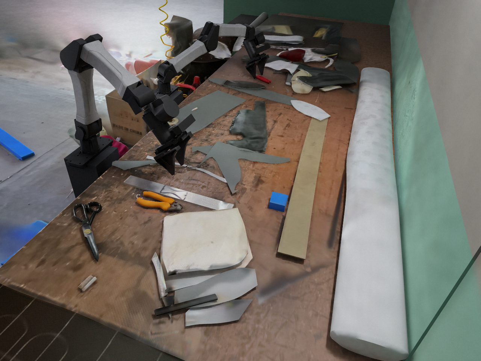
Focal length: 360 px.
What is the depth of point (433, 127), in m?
0.976
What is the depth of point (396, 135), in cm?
153.0
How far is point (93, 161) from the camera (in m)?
1.342
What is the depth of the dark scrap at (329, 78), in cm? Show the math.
Real size ≈ 27.2 cm
Edge pixels: (302, 81), (348, 77)
Size in the image = √((348 - 302)² + (81 - 77)²) = 46 px
Distance from the camera = focal length × real size / size in the image = 360 × 27.2 / 46 = 212.9 cm
